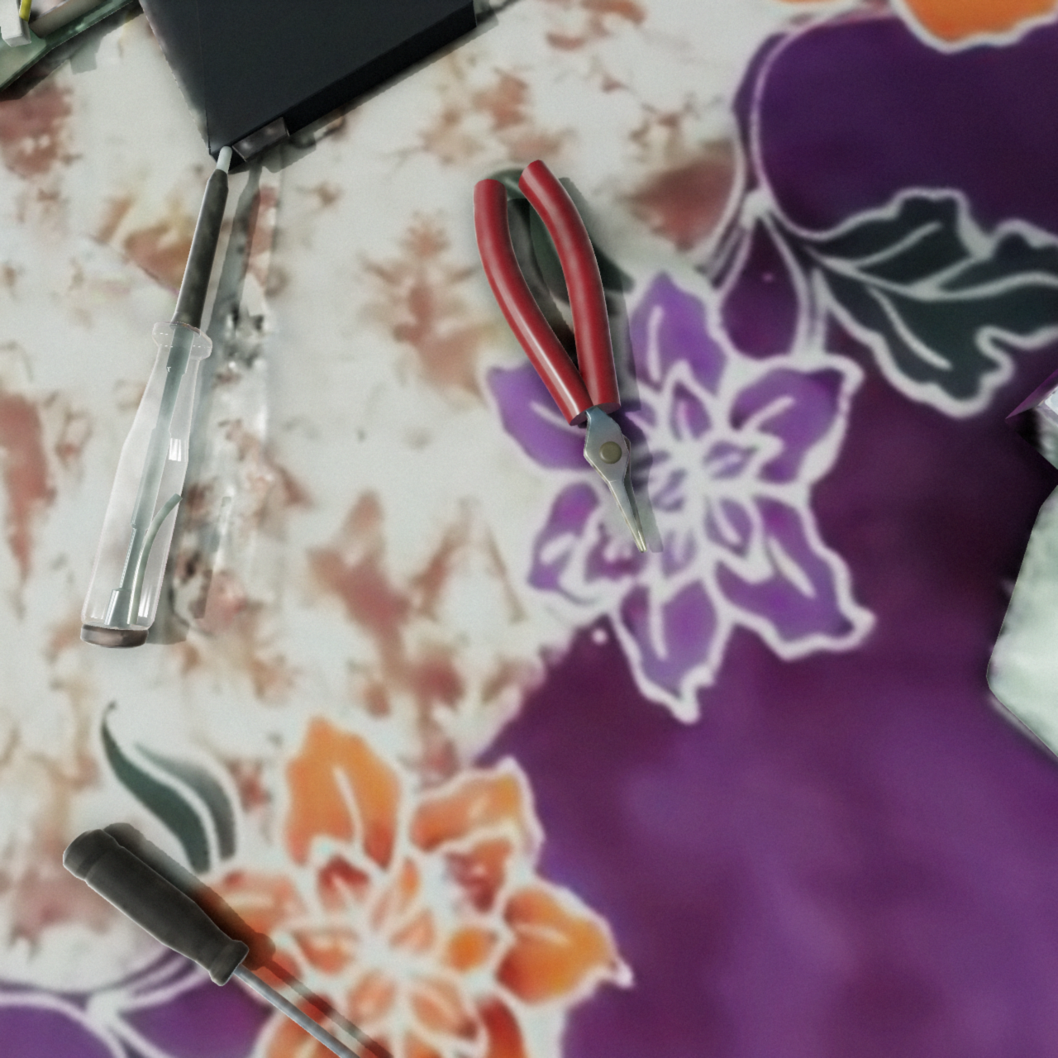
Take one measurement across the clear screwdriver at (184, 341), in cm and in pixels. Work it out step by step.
Actual size ≈ 13.6 cm
Endpoints: (110, 647), (231, 150)
Size in pixels = sqrt((231 - 110)^2 + (647 - 150)^2) = 512 px
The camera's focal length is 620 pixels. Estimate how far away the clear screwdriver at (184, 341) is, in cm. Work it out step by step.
Depth = focal length * actual size / size in pixels = 620 * 13.6 / 512 = 16.5 cm
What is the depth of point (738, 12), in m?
0.174
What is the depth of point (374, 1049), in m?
0.151
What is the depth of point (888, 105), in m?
0.169
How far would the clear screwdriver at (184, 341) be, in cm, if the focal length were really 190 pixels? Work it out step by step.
Depth = focal length * actual size / size in pixels = 190 * 13.6 / 512 = 5.0 cm
